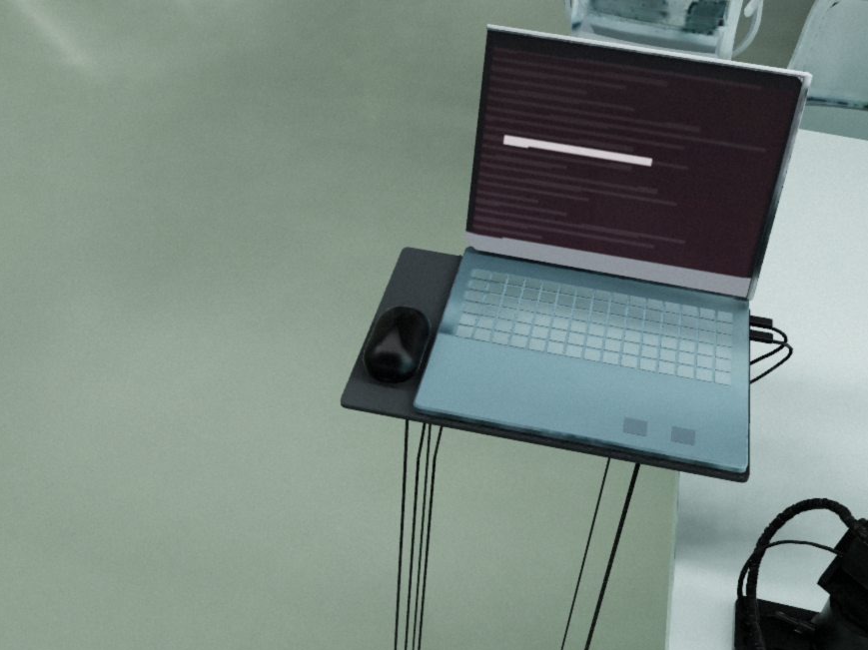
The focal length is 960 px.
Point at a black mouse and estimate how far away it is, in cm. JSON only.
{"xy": [404, 348], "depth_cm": 92.1}
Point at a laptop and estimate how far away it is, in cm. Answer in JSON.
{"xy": [638, 254], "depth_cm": 102.9}
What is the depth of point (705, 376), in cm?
95.2
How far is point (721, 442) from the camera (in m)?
0.895
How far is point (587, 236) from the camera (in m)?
1.028
